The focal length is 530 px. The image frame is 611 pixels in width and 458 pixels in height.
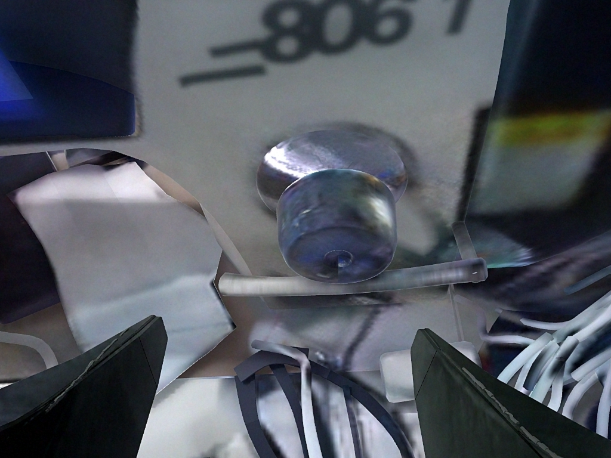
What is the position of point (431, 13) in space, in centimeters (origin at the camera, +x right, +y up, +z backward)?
(3.5, 6.1, -15.0)

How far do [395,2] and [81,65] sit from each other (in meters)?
0.095

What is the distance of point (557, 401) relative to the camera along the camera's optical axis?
22.6 cm

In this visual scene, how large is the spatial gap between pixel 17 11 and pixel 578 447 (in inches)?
6.54

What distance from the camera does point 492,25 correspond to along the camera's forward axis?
153mm

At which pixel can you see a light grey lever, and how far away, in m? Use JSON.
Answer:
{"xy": [435, 273], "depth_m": 0.210}

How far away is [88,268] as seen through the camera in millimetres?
310

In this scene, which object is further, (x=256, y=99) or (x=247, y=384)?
(x=247, y=384)

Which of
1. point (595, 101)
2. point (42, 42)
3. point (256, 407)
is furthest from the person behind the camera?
point (256, 407)

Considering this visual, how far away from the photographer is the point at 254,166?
20.2 centimetres

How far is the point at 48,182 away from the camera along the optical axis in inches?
13.99

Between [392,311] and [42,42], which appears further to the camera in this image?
[392,311]

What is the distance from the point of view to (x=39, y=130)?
0.607ft

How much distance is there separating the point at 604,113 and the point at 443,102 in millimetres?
58

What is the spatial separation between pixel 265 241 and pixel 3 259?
0.188 metres

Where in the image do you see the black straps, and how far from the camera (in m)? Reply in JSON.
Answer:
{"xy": [262, 446], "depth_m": 0.255}

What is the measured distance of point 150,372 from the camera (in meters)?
0.133

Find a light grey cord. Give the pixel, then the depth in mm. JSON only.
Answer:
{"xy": [45, 355], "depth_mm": 286}

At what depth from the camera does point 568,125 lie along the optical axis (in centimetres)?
18.8

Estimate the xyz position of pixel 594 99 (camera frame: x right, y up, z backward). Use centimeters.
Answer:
(9.7, 4.3, -17.8)
